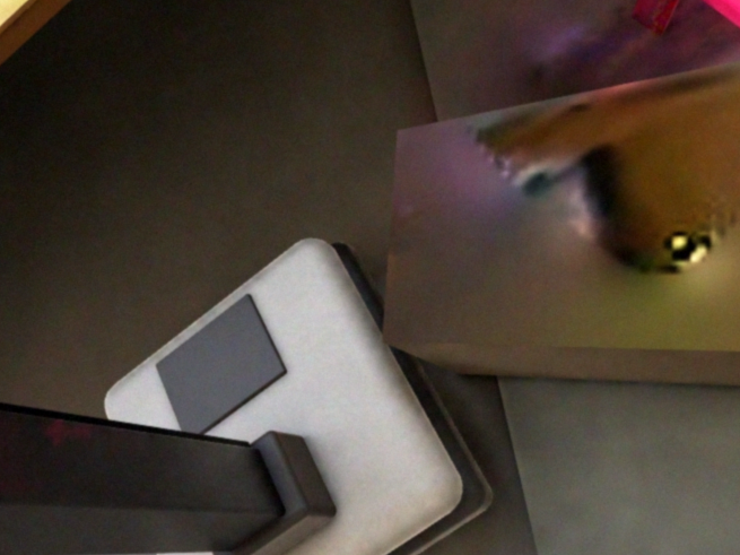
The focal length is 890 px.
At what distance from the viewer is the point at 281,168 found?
167.8cm

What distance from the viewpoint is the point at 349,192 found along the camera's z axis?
1.59 m

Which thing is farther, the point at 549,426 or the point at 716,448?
the point at 549,426

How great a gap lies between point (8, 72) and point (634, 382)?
163.2 centimetres

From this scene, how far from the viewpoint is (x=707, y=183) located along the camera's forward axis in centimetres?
103.5

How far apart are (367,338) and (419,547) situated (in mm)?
305

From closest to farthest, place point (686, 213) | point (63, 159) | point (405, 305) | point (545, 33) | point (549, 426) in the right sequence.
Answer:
point (686, 213)
point (405, 305)
point (549, 426)
point (545, 33)
point (63, 159)

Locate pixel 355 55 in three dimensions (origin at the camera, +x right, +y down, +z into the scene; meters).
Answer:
(-0.028, -0.416, 1.666)

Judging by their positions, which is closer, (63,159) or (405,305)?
(405,305)

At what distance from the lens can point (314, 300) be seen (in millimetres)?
1326

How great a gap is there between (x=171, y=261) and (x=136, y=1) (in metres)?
0.65

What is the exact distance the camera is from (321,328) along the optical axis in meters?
1.31

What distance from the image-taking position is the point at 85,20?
2.05m

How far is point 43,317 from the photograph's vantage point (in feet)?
6.12

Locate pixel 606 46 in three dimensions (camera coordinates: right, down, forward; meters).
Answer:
(0.384, -0.375, 1.434)

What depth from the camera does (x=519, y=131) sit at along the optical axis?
1.16 m

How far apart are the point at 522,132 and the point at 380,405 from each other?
0.42 m
